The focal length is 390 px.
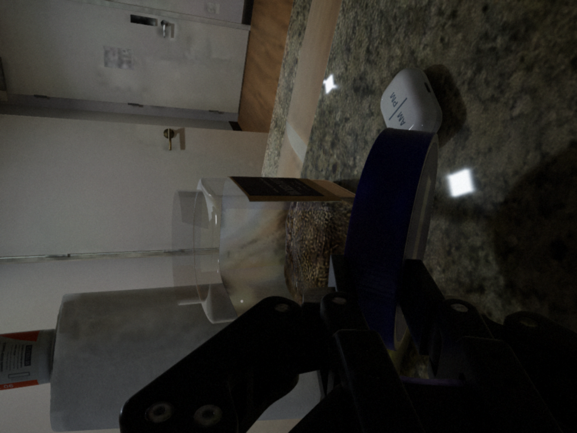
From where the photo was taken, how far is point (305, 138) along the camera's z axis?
71.8 cm

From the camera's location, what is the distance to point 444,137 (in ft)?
0.912

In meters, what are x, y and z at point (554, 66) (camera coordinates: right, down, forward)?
(0.139, -0.079, 0.205)

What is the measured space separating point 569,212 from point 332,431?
0.608 feet

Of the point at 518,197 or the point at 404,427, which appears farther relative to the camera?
the point at 518,197

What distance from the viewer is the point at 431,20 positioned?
288 mm

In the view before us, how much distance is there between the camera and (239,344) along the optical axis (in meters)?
0.100

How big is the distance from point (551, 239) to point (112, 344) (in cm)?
37.3

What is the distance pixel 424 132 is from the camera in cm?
18.7

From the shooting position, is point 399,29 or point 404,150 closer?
point 404,150

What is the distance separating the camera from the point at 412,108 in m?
0.277

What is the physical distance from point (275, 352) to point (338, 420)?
3.9 cm

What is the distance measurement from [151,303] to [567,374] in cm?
39.6

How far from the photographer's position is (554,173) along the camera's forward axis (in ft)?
0.674

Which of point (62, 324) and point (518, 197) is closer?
point (518, 197)

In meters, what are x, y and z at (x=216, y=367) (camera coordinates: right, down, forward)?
(-0.017, 0.035, 0.091)

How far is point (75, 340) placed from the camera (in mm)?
373

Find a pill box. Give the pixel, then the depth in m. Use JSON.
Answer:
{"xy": [409, 84], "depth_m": 0.281}
